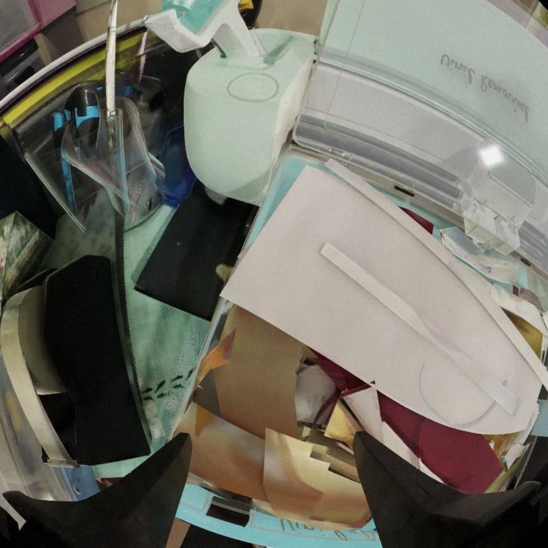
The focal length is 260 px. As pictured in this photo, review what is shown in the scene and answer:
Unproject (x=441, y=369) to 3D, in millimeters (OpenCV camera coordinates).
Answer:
(111, 64, 141)

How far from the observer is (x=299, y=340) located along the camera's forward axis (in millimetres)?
141

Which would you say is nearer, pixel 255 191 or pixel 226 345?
pixel 226 345

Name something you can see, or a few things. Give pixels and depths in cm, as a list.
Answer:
- black tape dispenser (66,333): 15.0 cm
- long white paper strip (456,262): 15.4 cm
- clear container (69,187): 17.3 cm
- large white paper sheet (367,327): 14.4 cm

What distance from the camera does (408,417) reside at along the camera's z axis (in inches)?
5.51

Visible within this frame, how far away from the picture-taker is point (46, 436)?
107 millimetres

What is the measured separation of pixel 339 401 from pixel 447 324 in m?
0.088

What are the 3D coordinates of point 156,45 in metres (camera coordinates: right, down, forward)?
(-0.138, -0.271, 0.201)

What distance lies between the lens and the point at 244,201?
9.39 inches

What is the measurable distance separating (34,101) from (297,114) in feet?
1.031

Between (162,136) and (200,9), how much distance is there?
212 millimetres

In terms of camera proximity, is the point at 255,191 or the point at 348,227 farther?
the point at 255,191

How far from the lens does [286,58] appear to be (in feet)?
0.519

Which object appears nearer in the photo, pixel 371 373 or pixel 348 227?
pixel 371 373

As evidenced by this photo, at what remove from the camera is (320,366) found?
0.468 ft

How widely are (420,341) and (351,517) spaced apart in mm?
136

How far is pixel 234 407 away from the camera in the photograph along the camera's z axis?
0.440 feet

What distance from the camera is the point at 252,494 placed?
0.127 metres
